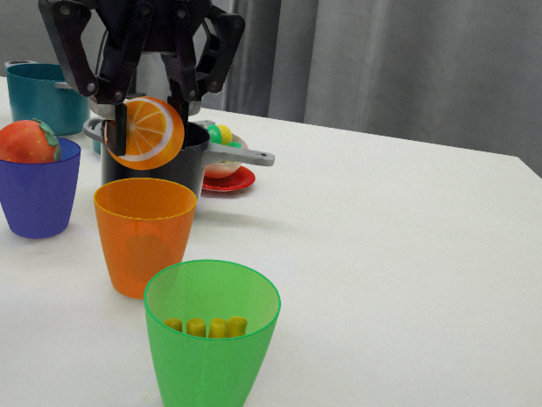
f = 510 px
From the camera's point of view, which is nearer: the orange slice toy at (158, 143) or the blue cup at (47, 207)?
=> The orange slice toy.
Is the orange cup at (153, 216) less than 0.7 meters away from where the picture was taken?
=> Yep.
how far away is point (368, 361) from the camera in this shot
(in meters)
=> Approx. 0.379 meters.
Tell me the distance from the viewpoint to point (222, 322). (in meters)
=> Approx. 0.318 meters.
